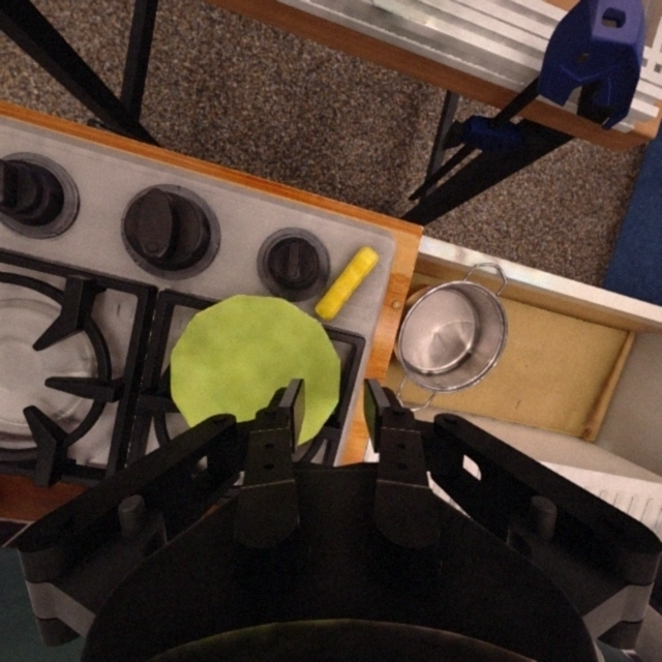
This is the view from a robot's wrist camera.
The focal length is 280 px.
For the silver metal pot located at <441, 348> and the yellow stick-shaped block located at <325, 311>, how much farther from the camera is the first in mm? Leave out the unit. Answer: 82
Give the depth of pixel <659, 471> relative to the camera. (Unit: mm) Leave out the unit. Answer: 284
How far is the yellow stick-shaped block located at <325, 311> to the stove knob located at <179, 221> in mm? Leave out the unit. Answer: 103
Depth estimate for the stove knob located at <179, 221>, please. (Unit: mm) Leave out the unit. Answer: 164
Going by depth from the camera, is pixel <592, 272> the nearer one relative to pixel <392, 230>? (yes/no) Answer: No
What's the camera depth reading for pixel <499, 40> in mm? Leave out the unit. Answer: 184
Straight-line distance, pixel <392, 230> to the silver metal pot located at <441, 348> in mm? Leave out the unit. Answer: 124
